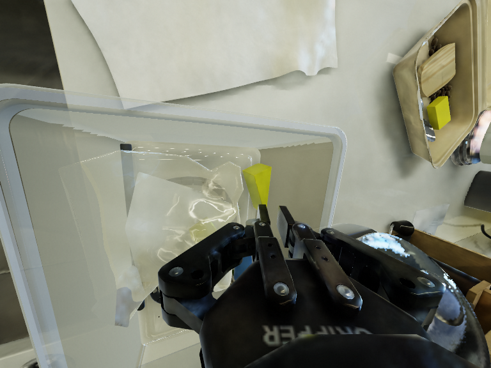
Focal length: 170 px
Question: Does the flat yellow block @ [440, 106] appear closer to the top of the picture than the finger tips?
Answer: Yes.

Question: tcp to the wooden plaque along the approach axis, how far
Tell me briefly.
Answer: 187 millimetres from the fingertips.

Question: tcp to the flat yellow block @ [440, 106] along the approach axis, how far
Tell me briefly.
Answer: 201 millimetres from the fingertips.

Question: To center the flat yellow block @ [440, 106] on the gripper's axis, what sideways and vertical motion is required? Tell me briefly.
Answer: It's 349 millimetres to the right and 128 millimetres up.

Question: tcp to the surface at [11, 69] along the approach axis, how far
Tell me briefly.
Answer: 126 millimetres from the fingertips.

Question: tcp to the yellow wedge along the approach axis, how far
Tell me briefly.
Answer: 41 millimetres from the fingertips.

